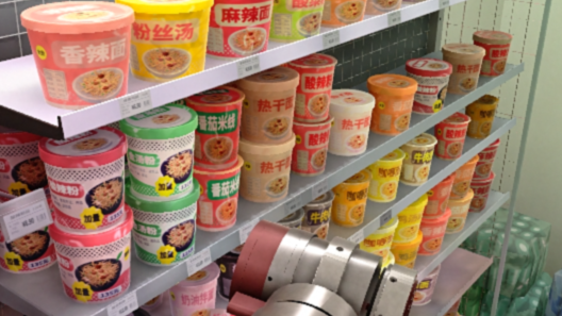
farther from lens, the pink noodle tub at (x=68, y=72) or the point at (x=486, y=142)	the point at (x=486, y=142)
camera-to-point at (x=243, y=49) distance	1073 mm
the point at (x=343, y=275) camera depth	629 mm
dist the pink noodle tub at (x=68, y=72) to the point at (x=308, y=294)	426 mm
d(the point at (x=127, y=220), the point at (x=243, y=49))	310 mm
